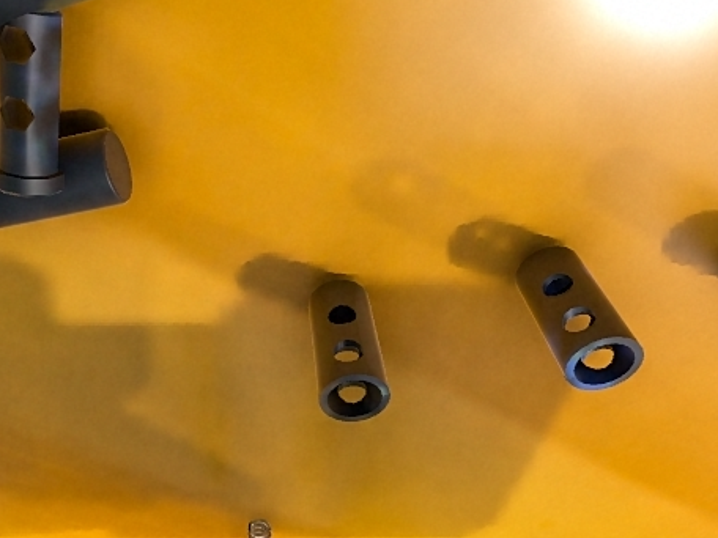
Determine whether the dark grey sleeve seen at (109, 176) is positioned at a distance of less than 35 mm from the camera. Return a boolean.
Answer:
False
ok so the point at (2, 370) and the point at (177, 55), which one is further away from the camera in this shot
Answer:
The point at (2, 370)
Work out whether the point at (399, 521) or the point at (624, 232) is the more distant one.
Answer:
The point at (399, 521)
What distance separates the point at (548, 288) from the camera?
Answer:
90 mm
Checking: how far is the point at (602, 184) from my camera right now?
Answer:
83 mm
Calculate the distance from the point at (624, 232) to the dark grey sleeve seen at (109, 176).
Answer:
65 mm
